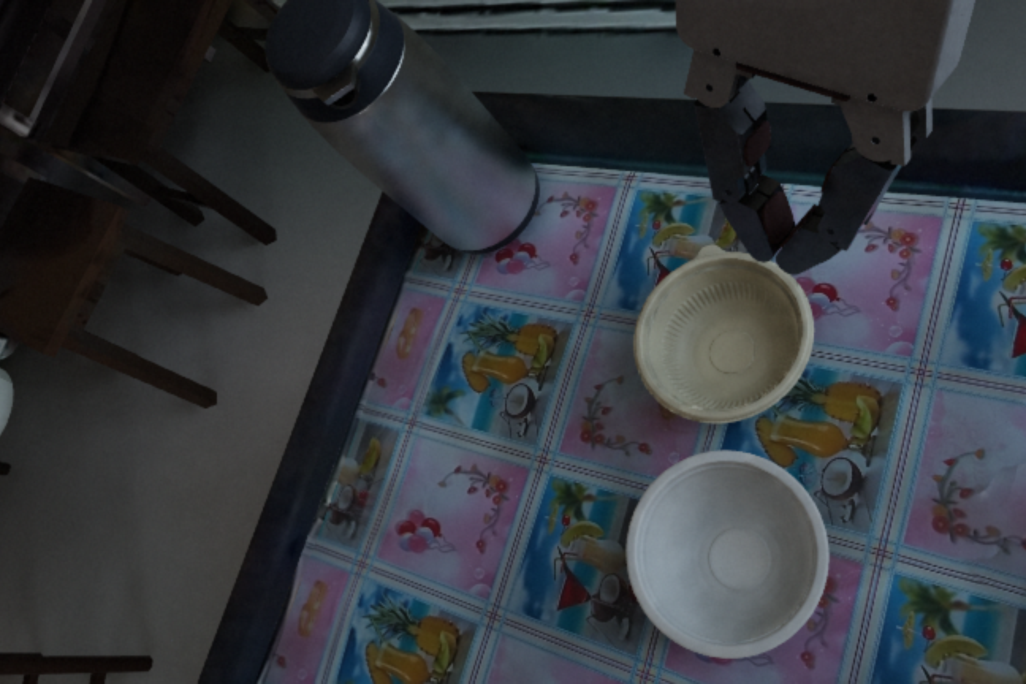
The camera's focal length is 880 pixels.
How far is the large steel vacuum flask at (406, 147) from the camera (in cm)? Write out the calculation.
Physical span ≈ 12.0 cm
Opposite edges: (372, 182), (467, 87)
Apparent span = √((467 - 372)² + (182 - 87)²) = 134 px
Distance from the camera = focal length × physical span / apparent span = 880 × 12.0 / 134 = 78.8 cm
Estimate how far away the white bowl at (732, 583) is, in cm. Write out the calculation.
Physical span ≈ 15.1 cm
Opposite edges: (653, 481), (801, 628)
Apparent span = √((801 - 653)² + (628 - 481)²) = 209 px
Distance from the camera = focal length × physical span / apparent span = 880 × 15.1 / 209 = 63.6 cm
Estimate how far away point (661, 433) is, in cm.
76.9
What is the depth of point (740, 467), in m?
0.678
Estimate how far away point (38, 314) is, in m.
1.672
